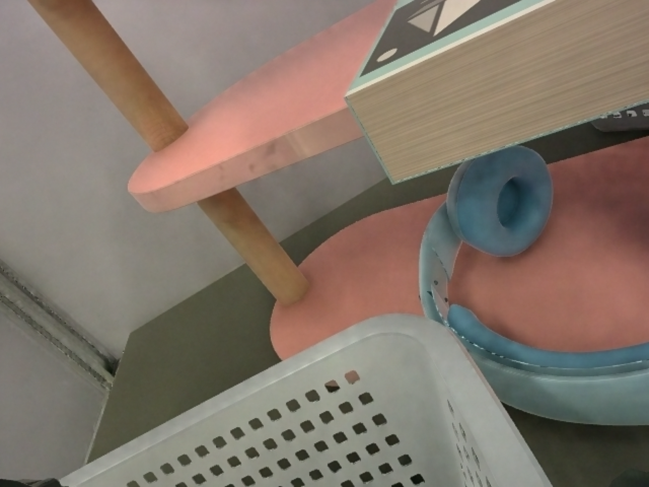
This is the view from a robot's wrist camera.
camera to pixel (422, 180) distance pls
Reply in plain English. 51.3 centimetres.
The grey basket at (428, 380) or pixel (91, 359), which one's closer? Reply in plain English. The grey basket at (428, 380) is closer to the camera.
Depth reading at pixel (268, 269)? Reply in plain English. The camera is 39.7 centimetres from pixel (268, 269).
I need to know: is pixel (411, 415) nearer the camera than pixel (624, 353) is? no
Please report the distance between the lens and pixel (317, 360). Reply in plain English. Close to 22.7 centimetres.
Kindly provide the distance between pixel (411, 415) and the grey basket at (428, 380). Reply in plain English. Around 3.0 centimetres.
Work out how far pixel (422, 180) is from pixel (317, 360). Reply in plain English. Best guess: 32.9 centimetres.
